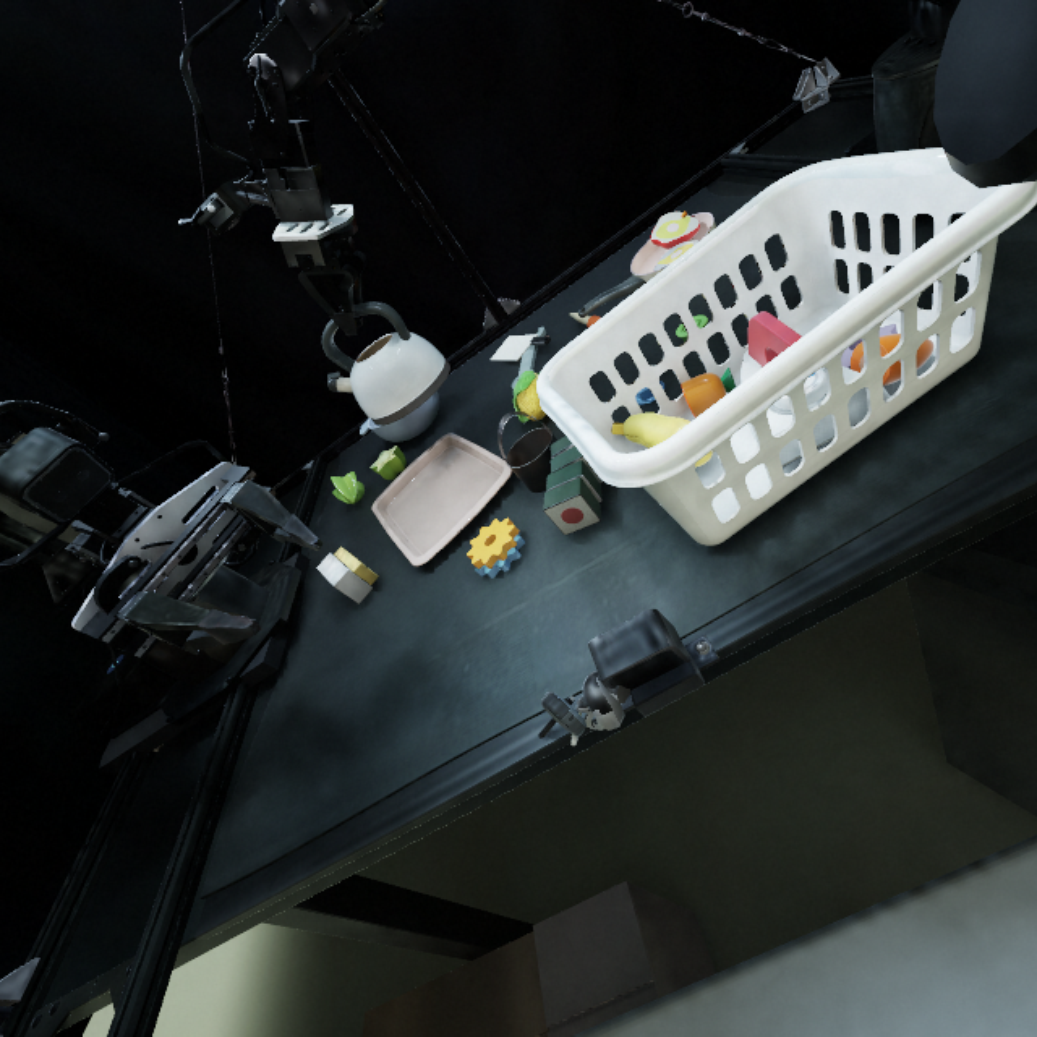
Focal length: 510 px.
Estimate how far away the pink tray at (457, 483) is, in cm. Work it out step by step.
Real size ≈ 15.2 cm
Opposite edges: (392, 541), (484, 448)
Size in the image = sqrt((484 - 392)^2 + (541 - 448)^2) = 131 px
Distance from the camera = focal length * real size / size in the image = 510 * 15.2 / 131 = 59.2 cm
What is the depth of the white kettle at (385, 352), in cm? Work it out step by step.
Real size ≈ 10.5 cm
Opposite edges: (350, 392), (407, 329)
Size in the image = sqrt((407 - 350)^2 + (392 - 329)^2) = 85 px
Distance from the camera = focal length * real size / size in the image = 510 * 10.5 / 85 = 63.0 cm
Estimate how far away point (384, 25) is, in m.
0.665
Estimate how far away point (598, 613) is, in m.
0.372
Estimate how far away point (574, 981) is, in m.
0.668
